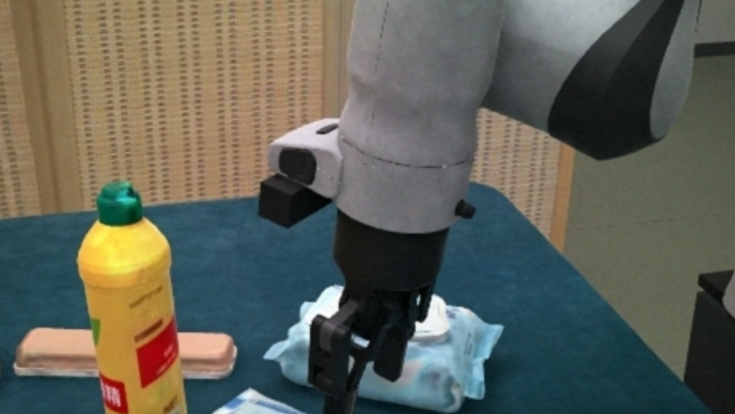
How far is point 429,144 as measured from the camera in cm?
50.0

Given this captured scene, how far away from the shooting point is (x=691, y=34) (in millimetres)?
510

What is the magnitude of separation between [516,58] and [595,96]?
56mm

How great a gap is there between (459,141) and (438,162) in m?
0.018

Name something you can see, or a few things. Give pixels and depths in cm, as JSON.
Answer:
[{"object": "yellow bottle", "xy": [143, 382], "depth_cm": 60.1}, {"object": "pink long case", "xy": [56, 347], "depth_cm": 78.5}]

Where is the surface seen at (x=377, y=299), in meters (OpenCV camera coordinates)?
(0.007, 0.061, 0.568)

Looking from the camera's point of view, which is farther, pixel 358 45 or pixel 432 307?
pixel 432 307

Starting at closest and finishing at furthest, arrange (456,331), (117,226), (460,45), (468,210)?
(460,45), (468,210), (117,226), (456,331)

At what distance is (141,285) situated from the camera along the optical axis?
575 millimetres

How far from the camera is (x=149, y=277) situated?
1.890 feet

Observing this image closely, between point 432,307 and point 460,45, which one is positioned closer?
point 460,45

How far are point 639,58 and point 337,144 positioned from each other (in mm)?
184

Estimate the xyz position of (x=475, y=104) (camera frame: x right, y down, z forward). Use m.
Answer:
(0.063, -0.060, 0.505)

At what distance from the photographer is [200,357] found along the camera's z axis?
2.535 ft

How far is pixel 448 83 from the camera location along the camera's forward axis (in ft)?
1.577

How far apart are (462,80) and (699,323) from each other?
1.856 ft

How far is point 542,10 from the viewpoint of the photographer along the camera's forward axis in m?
0.518

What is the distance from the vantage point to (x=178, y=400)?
628 mm
